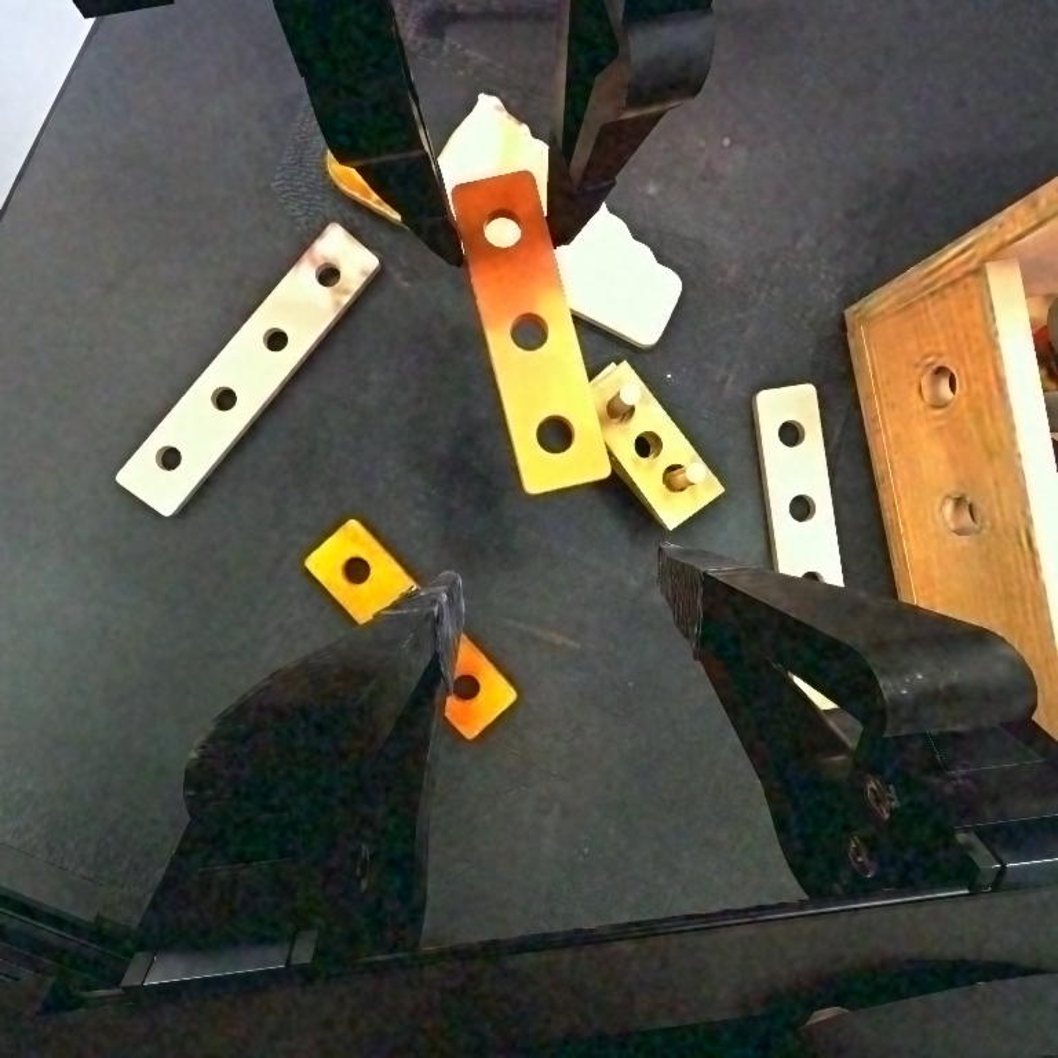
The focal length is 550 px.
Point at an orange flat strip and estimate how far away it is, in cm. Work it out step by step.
Position in the image: (391, 576)
Opposite edges: (336, 598), (387, 551)
Size in the image = √((387 − 336)² + (598 − 551)²) = 69 px
True size ≈ 3.0 cm
Depth = focal length × true size / size in the image = 550 × 3.0 / 69 = 23.9 cm
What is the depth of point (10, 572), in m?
0.243
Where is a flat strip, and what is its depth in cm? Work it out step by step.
Position in the image: (565, 387)
Opposite edges: (491, 176), (569, 487)
Size in the image = √((569 − 491)² + (487 − 176)²) = 321 px
True size ≈ 10.8 cm
Depth = focal length × true size / size in the image = 550 × 10.8 / 321 = 18.5 cm
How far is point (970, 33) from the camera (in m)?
0.271
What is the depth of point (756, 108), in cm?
26.5
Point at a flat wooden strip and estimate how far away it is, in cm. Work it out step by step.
Position in the image: (791, 558)
Opposite edges: (782, 387), (808, 571)
Size in the image = √((808 − 782)² + (571 − 387)²) = 186 px
True size ≈ 8.7 cm
Depth = focal length × true size / size in the image = 550 × 8.7 / 186 = 25.7 cm
